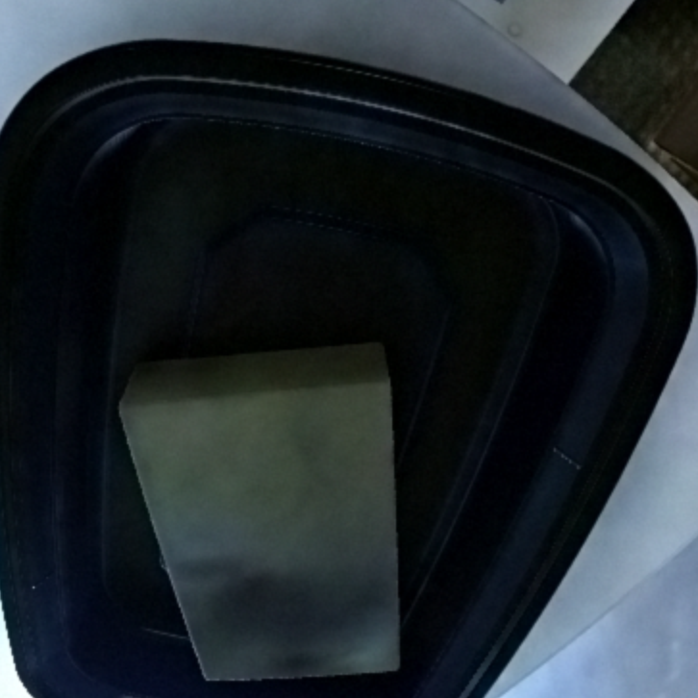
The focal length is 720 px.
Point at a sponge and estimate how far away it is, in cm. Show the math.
Pixel: (310, 564)
Edges: (154, 526), (395, 505)
Apparent size = √((395 - 154)² + (526 - 505)²) = 242 px
Physical size ≈ 6.6 cm
Distance from the camera = focal length · physical size / apparent size = 720 · 6.6 / 242 = 19.6 cm
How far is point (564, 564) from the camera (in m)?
0.179
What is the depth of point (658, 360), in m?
0.146
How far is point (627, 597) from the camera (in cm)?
25.4
